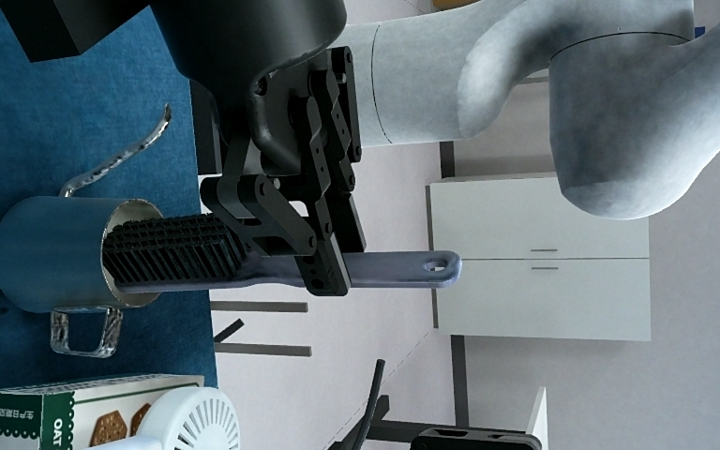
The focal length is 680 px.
How far away from the viewer does the silver metal pitcher at (68, 281) sit?

0.377 meters.

For the log: distance between the spot at pixel (35, 199) and the silver metal pitcher at (68, 281)?

0.065 meters.

hey which is further back, the spot at pixel (305, 7) or the spot at pixel (188, 247)

The spot at pixel (188, 247).

Between the spot at pixel (297, 88) and the spot at pixel (414, 142), which is at greater depth?

The spot at pixel (414, 142).

Which of the spot at pixel (35, 199) and the spot at pixel (333, 92) is at the front, depth-wise?

The spot at pixel (333, 92).

distance from the spot at pixel (414, 142) to the spot at pixel (333, 92)?

0.305 meters.

What is the true 3D distance from the spot at pixel (305, 7) to the spot at pixel (222, 54)?

0.035 meters.

Can you tell how far the spot at pixel (222, 54) is from the camera?

0.253 meters.

